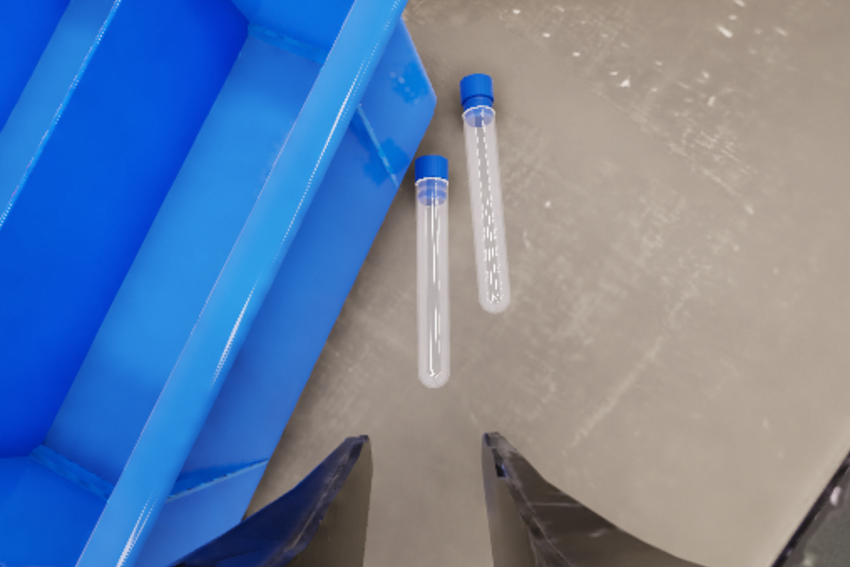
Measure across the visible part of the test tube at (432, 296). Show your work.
True span ≈ 7.6 cm
Edges: (431, 177), (434, 387)
Span in the image = √((434 − 431)² + (387 − 177)²) = 210 px
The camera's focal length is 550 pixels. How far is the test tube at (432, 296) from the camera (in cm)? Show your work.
Depth = focal length × true span / span in the image = 550 × 7.6 / 210 = 19.9 cm
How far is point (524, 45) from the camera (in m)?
0.216
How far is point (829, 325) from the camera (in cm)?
18.9
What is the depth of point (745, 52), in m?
0.205
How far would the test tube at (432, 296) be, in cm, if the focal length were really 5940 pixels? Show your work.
Depth = focal length × true span / span in the image = 5940 × 7.6 / 210 = 215.0 cm
